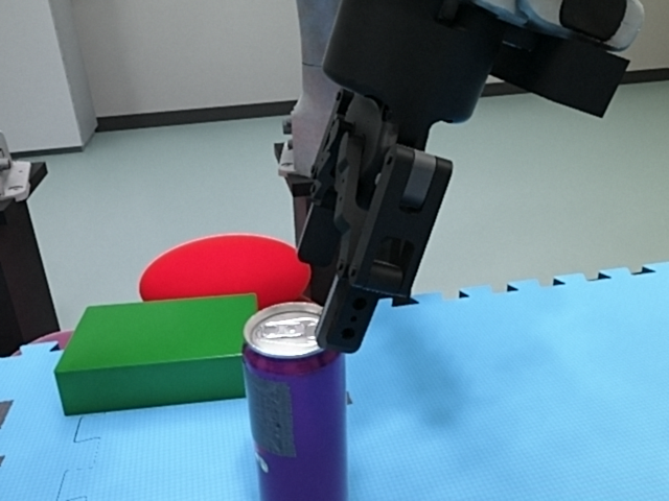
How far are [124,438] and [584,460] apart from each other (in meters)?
0.343

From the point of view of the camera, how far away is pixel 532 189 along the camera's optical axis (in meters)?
2.069

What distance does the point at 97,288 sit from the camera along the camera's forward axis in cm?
154.9

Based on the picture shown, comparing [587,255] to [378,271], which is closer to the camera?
[378,271]

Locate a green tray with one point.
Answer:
(106, 356)

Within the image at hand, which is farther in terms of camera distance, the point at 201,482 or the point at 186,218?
the point at 186,218

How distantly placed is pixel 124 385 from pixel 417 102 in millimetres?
353

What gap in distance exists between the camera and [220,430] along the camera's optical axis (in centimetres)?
46.3

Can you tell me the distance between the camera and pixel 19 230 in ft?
2.487

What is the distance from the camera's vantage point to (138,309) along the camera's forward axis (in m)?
0.550

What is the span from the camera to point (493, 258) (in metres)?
1.599

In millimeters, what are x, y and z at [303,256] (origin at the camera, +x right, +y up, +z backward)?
(-19, -3, -358)

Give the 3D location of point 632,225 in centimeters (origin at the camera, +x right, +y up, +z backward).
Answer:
(88.2, 7.3, -174.8)

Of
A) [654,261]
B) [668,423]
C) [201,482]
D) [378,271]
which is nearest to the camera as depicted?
[378,271]

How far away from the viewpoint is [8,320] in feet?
2.348

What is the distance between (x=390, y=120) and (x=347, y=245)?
0.185ft

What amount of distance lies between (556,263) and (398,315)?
107.7cm

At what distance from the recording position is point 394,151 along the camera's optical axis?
22.6 centimetres
